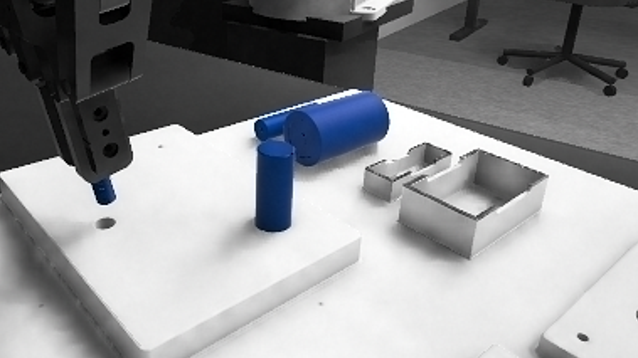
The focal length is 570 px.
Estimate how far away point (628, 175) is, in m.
0.338
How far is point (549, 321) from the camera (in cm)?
21.4
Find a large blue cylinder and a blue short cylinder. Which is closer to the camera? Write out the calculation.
Large blue cylinder: pixel (359, 121), depth ≈ 32.8 cm
Blue short cylinder: pixel (273, 214), depth ≈ 23.8 cm
Depths: 23.8 < 32.8
Answer: blue short cylinder
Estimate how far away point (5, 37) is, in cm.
22.2
